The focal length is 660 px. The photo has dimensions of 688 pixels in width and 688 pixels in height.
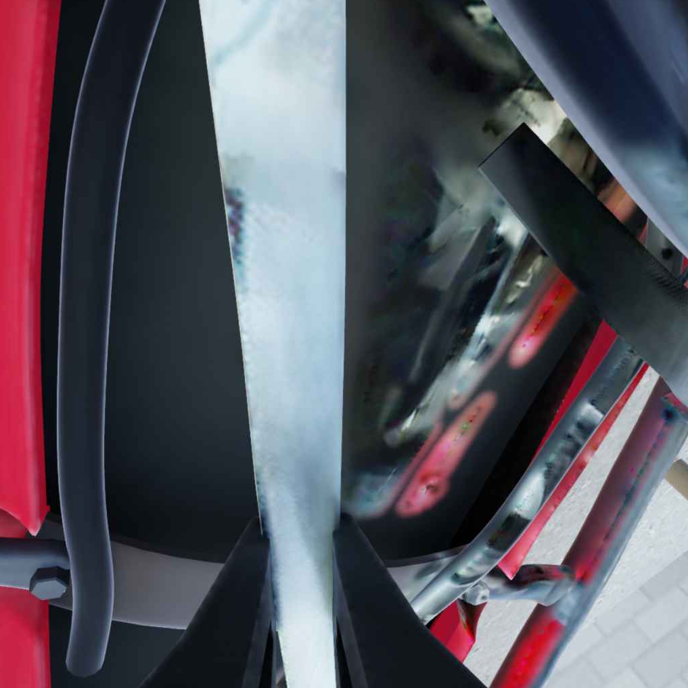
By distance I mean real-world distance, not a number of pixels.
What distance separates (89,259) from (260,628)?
12.3 centimetres

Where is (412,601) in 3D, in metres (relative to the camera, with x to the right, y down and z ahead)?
(0.029, 0.108, 0.280)

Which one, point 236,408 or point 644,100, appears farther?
point 236,408

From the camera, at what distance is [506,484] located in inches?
13.12

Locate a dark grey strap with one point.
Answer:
(655, 308)

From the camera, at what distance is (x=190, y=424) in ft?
0.81

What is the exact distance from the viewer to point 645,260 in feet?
0.62

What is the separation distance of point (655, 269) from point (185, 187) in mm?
141

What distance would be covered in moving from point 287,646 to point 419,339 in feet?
0.54

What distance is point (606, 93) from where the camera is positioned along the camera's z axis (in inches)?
4.29

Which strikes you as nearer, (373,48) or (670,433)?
(373,48)

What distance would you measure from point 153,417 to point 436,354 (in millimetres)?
111

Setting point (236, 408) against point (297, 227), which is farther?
point (236, 408)

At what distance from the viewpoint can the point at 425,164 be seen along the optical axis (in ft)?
0.71

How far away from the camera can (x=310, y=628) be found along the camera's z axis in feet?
0.34

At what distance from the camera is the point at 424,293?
0.25 meters

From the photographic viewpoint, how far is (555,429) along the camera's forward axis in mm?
256

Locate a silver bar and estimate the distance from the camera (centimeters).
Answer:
(281,291), 7.5 centimeters

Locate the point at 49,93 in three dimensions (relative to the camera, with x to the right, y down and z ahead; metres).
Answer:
(-0.069, -0.059, 0.156)
